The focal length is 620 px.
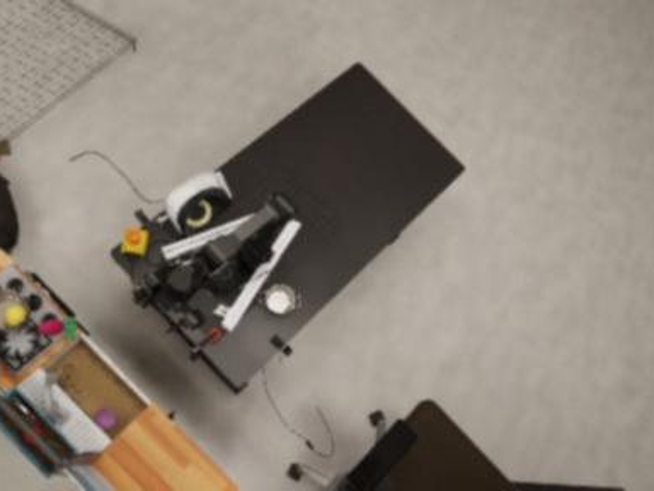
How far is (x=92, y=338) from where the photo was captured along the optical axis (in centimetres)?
258.4

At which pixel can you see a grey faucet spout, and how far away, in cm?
(50,404), 175.6 cm

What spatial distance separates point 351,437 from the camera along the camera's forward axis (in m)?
2.681

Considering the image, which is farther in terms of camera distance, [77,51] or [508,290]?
[508,290]

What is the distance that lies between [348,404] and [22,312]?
1.384 metres

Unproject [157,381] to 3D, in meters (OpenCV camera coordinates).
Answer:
(-0.699, 0.560, 2.585)

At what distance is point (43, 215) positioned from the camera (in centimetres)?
270.0

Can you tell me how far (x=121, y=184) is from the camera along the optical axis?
2.818 meters

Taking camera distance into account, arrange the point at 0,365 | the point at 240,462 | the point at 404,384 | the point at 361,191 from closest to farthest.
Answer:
the point at 0,365 < the point at 361,191 < the point at 240,462 < the point at 404,384

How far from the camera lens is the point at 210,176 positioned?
81.25 inches

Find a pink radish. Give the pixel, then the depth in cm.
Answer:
(53, 326), 196.0 cm

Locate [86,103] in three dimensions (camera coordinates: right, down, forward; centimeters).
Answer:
(-111.4, -65.8, 290.6)

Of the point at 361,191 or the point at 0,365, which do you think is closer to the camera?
the point at 0,365

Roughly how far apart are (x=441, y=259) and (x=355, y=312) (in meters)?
0.534

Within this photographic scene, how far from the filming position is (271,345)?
6.601 feet

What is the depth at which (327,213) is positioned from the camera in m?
2.190

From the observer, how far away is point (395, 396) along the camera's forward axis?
2.781m

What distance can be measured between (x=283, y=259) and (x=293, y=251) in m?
0.047

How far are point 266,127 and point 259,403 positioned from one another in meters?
1.326
